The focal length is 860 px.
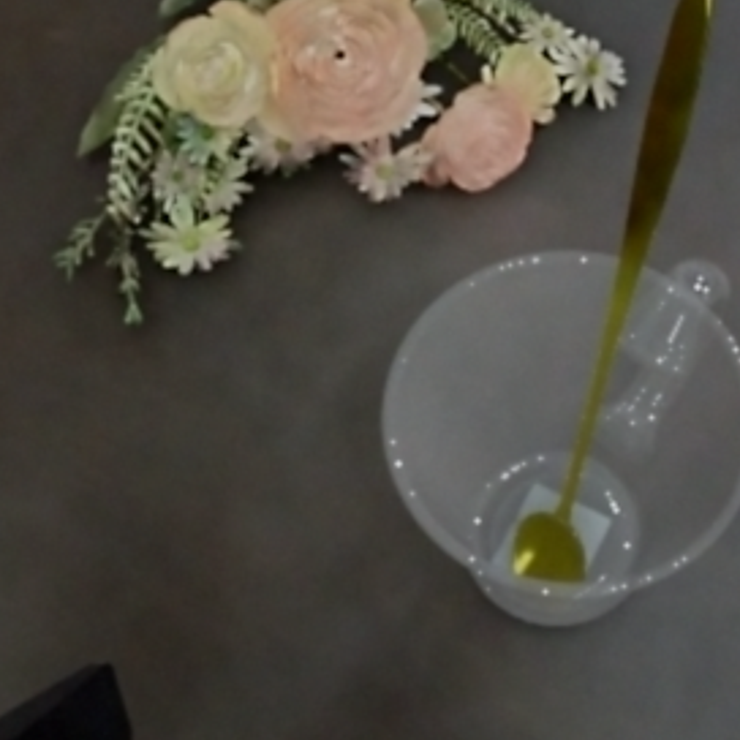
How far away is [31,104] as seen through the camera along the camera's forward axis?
408mm

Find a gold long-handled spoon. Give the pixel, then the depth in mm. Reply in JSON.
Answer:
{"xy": [657, 164], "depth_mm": 174}

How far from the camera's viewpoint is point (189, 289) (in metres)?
0.334

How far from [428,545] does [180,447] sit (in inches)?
3.79

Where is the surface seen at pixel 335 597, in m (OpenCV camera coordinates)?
(-0.011, 0.072, 0.269)

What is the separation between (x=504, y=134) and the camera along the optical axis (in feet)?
1.040

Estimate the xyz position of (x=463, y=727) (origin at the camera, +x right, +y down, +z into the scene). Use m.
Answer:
(0.027, 0.107, 0.243)

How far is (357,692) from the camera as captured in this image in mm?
253

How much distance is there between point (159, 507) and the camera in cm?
29.4

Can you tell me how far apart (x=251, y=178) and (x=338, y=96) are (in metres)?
0.073

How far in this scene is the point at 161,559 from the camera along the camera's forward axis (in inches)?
11.22

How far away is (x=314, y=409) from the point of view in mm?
300

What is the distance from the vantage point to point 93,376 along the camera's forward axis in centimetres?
32.4
